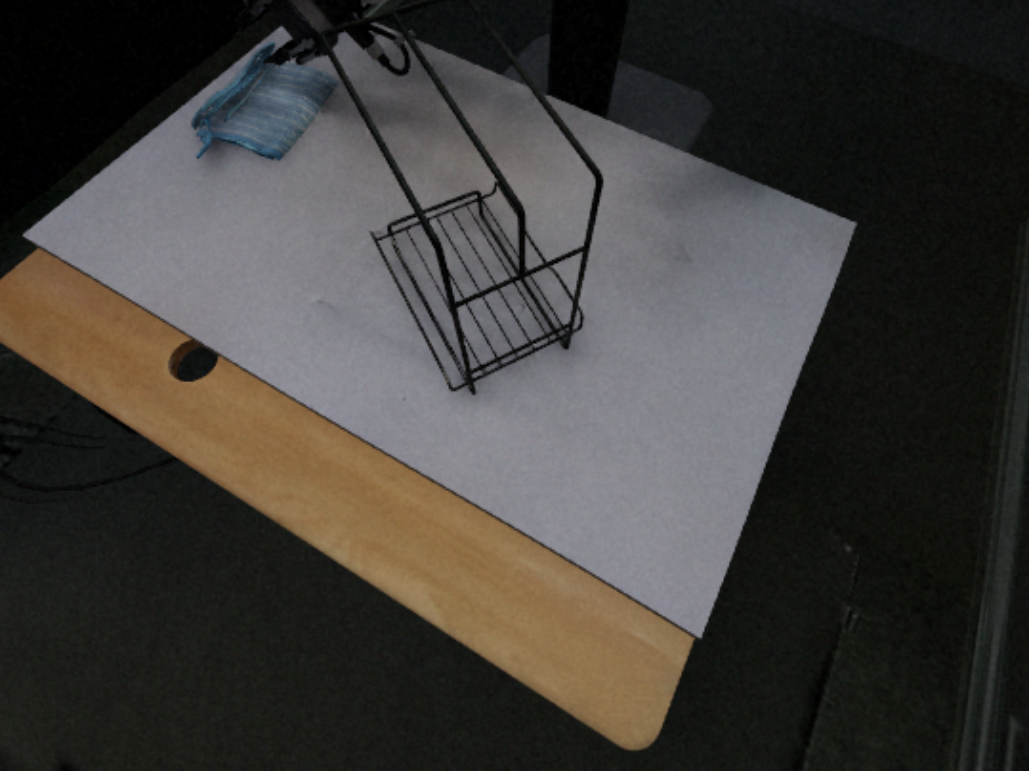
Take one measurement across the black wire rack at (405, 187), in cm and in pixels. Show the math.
Real size ≈ 28.6 cm
Edge pixels: (388, 9), (555, 343)
Size in pixels = √((555 − 388)² + (343 − 9)²) = 373 px
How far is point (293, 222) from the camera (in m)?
0.620
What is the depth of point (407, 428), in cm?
51.8
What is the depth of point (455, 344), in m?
0.559
